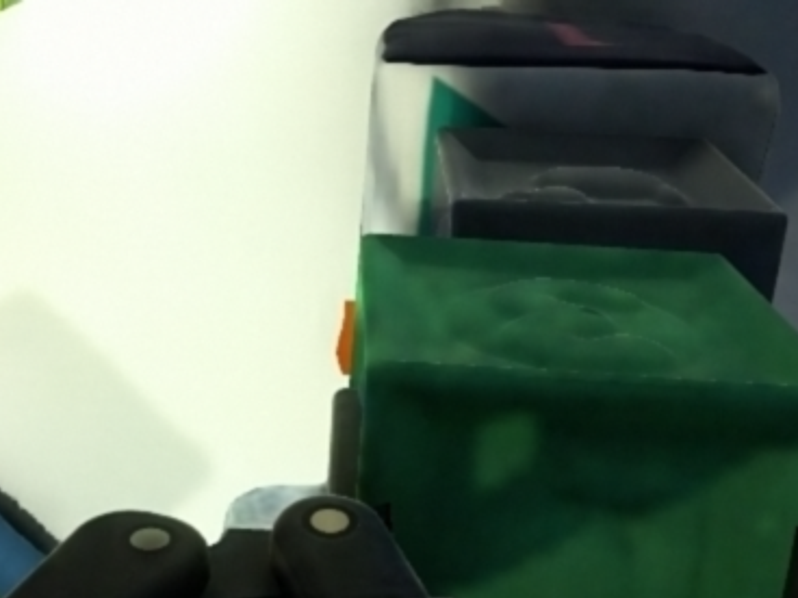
How far is the soft block located at (597, 70) laterally from where the fingertips are?
[A] left: 22 millimeters [B] right: 22 millimeters
Answer: [B]
From the fingertips, how far forward (along the gripper axis) is the soft block located at (597, 70)?
[A] 42 millimeters [B] 183 millimeters [C] 88 millimeters
Answer: [C]
